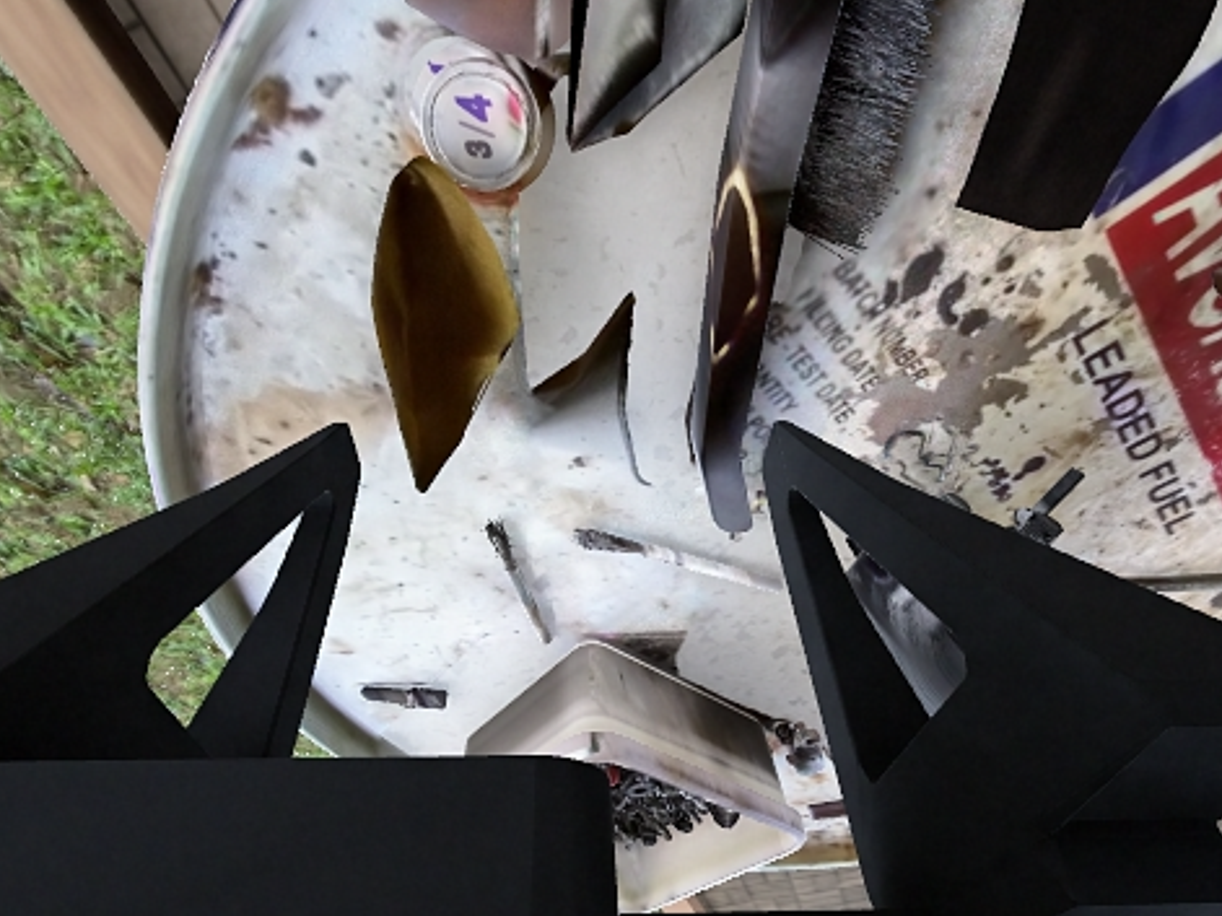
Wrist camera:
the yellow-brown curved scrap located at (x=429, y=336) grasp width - 3.9 centimeters
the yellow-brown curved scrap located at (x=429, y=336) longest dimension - 7.7 centimeters
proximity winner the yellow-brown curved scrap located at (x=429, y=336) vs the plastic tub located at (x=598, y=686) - the yellow-brown curved scrap
